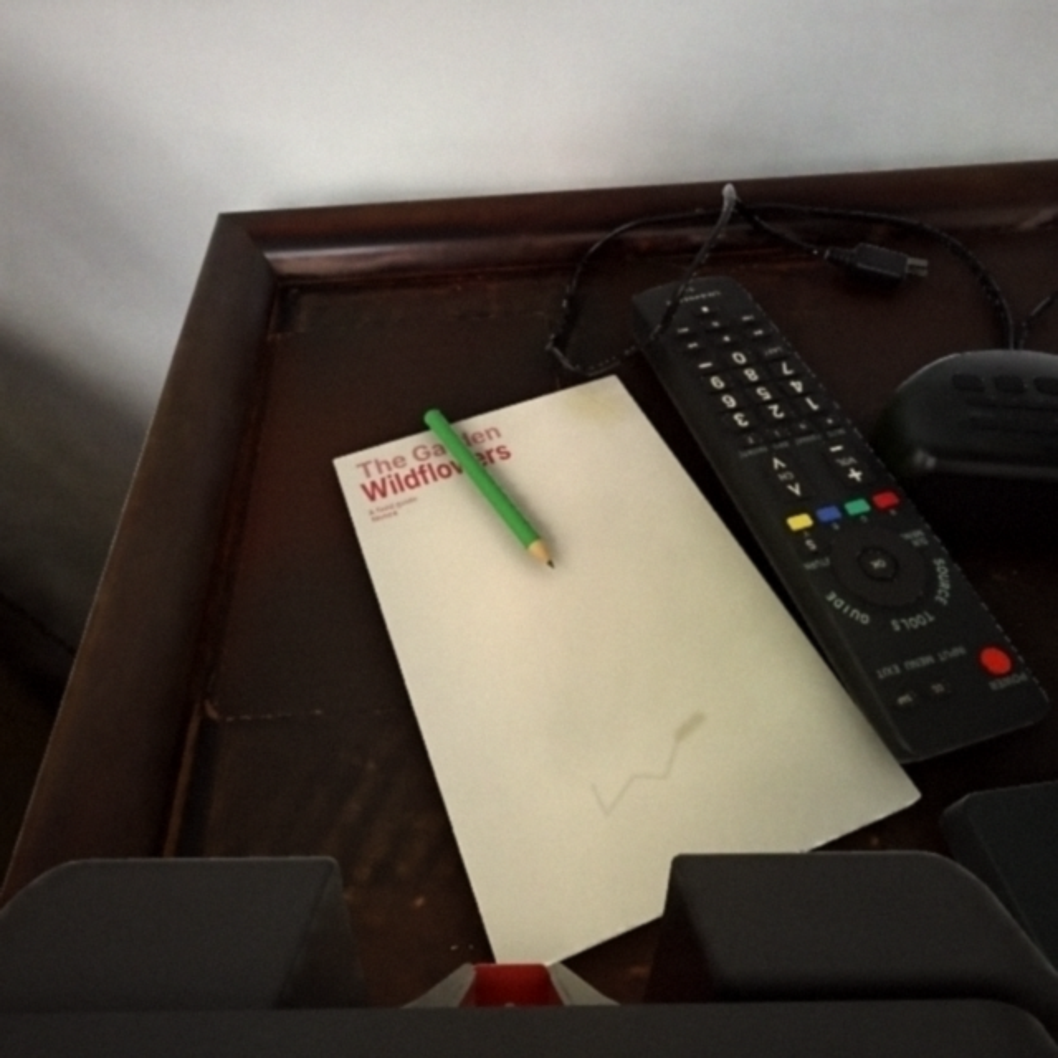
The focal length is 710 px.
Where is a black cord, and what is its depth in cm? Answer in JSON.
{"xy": [1007, 328], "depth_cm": 32.4}
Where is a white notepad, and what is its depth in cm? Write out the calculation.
Location: (567, 696)
Edges: (418, 720), (778, 600)
Size in pixels = √((778 − 418)² + (720 − 600)²) = 379 px
True size ≈ 12.2 cm
Depth = focal length × true size ÷ size in pixels = 710 × 12.2 ÷ 379 = 22.9 cm
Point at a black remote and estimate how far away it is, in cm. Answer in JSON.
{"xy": [933, 642], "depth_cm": 21.3}
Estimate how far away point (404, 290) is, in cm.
35.8
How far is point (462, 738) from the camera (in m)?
0.210
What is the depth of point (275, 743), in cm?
22.0
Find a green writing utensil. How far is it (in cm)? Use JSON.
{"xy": [538, 543], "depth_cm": 24.4}
